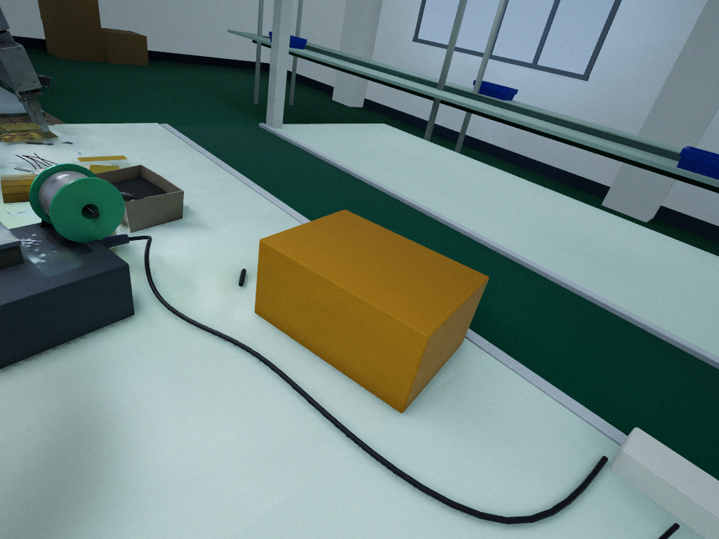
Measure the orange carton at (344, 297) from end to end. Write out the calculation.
Actual size ≈ 26.3 cm
Edge pixels: (258, 257), (456, 350)
Apparent size = √((456 - 258)² + (350 - 257)²) = 219 px
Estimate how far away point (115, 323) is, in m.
0.479
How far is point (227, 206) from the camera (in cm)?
79.8
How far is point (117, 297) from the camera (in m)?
0.462
